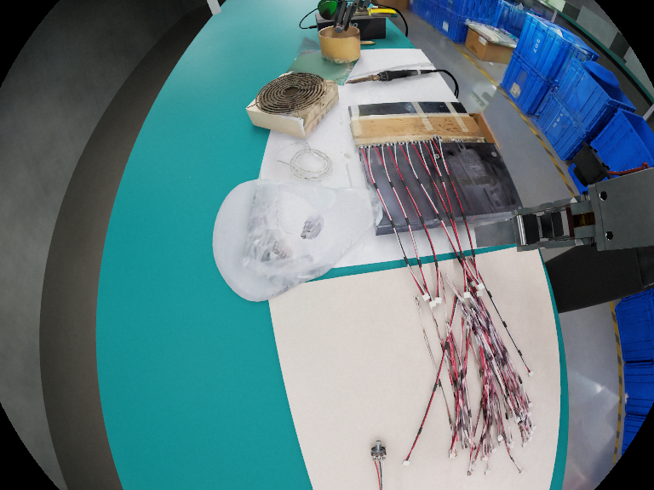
**Question:** Find the real distance, not the image one, between the translucent plastic bag at (304,229) and the beige sheet at (348,359). I need it in centimeters.
**Answer:** About 15.6 cm

**Question:** Which of these is closer to the viewer: the jig board at (404,121) or the potentiometer at (379,449)?
**Answer:** The potentiometer

**Question:** Can you tell if the tan cylindrical cup at (330,42) is closer to the camera than pixel (111,376)? Yes or no?
**Answer:** No

**Question:** What's the depth to the beige sheet at (348,359)? I need it in centimeters.
**Answer:** About 24.9 cm

**Question:** What distance is pixel (529,128) from the camera at? I need it in centimeters.
**Answer:** About 126.4 cm

**Question:** Tell me how far into the scene the translucent plastic bag at (304,229) sits, measured from the camera. I need it in centimeters.
**Answer:** About 29.2 cm

**Question:** How far away from the viewer does pixel (255,489) sit? I need it in centimeters.
**Answer:** About 19.8 cm

